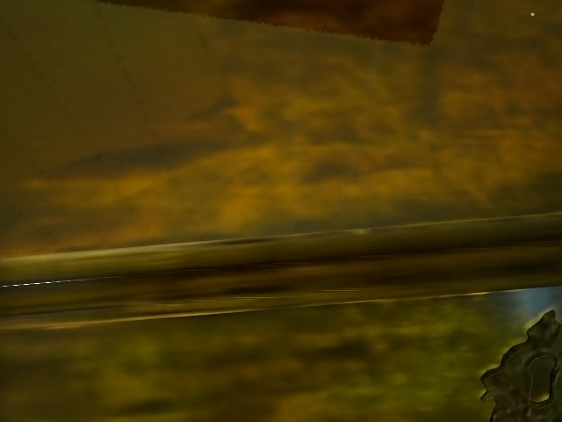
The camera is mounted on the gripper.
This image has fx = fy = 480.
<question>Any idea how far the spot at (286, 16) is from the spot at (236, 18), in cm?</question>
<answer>2.0 cm</answer>
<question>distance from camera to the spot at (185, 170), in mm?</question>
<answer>160 mm</answer>
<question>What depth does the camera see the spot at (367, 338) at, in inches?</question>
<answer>5.7 in</answer>
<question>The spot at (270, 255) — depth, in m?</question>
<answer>0.148 m</answer>
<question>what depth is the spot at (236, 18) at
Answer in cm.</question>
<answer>19.1 cm</answer>
